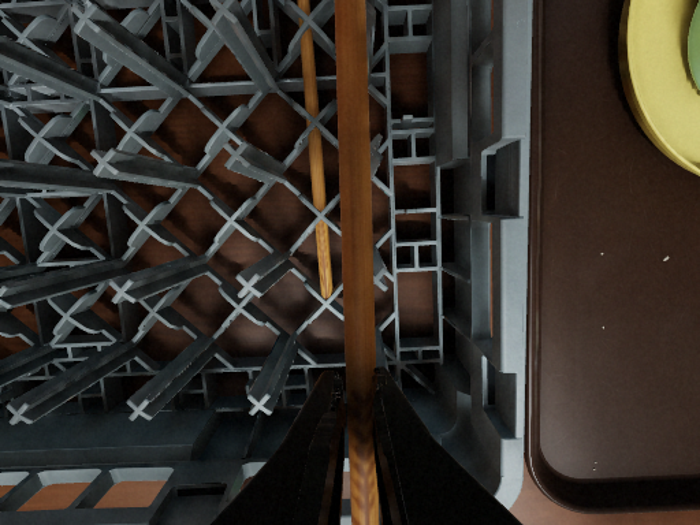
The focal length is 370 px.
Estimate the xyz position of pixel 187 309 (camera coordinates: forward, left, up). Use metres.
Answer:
(0.252, 0.111, -0.032)

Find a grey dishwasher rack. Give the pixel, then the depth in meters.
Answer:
(196,446), 0.211 meters

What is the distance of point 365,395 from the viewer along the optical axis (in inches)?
3.70

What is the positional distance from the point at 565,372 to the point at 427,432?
23.7cm

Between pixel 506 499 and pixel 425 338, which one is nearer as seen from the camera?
pixel 506 499

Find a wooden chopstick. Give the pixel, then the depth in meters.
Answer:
(361, 198), 0.088 meters

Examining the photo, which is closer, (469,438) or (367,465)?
(367,465)

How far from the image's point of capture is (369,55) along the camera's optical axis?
17.2 cm

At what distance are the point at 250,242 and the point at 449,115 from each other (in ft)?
0.472

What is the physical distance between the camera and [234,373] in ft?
0.848

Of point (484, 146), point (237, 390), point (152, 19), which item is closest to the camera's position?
point (484, 146)

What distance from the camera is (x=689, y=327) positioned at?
0.248m

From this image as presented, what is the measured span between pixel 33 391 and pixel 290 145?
0.186 m

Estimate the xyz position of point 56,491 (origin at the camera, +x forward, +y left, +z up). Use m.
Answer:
(0.272, 0.217, -0.169)

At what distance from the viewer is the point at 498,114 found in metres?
0.140

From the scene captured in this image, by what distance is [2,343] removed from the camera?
256 millimetres

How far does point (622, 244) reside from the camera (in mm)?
240

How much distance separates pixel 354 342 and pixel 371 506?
0.151ft

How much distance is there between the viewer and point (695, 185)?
0.770 ft
